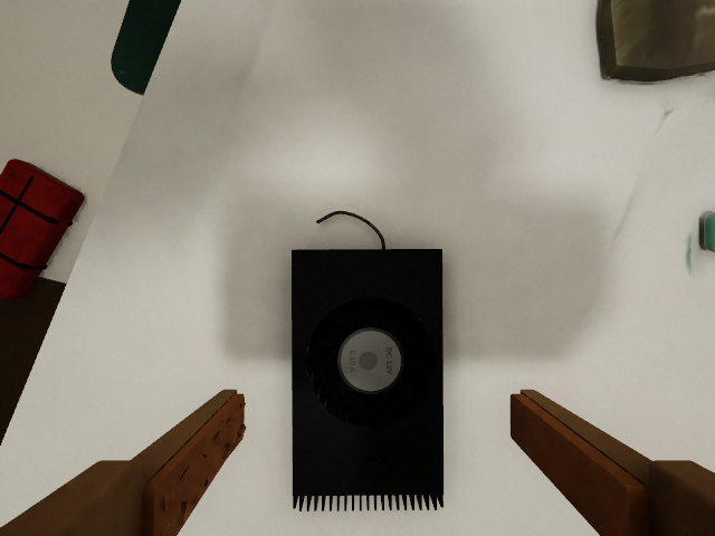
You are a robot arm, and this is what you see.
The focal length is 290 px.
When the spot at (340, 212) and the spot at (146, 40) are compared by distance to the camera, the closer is the spot at (340, 212).
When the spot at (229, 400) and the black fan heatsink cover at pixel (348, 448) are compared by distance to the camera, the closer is the spot at (229, 400).
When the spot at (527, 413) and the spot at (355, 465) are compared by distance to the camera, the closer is the spot at (527, 413).
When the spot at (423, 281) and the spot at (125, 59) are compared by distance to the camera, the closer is the spot at (423, 281).
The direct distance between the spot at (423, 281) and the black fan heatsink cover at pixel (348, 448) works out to 2.6 inches.
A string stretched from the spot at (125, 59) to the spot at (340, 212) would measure 35.7 inches.
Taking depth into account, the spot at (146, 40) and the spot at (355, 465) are 38.2 inches apart.
